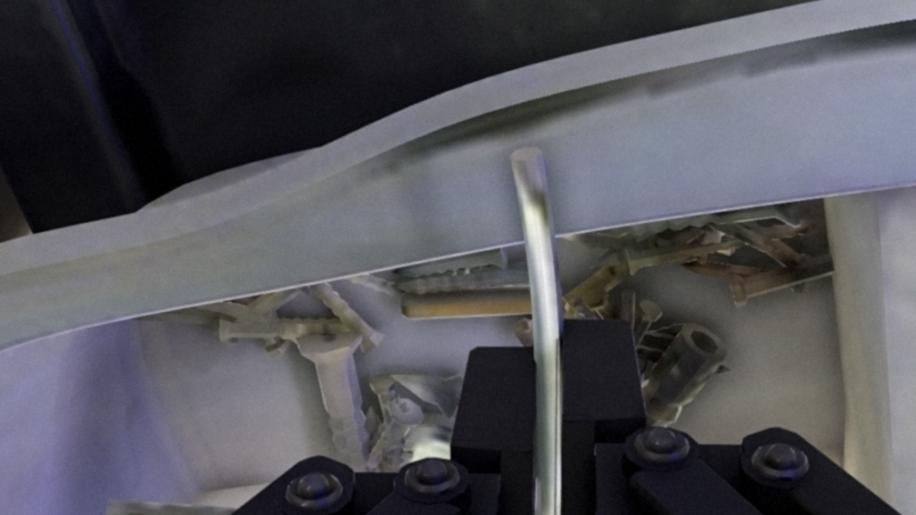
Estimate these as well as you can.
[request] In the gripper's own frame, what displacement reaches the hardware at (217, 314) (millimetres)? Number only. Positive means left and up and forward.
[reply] (59, -31, 71)
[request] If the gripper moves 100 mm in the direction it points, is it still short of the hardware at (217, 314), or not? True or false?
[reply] false
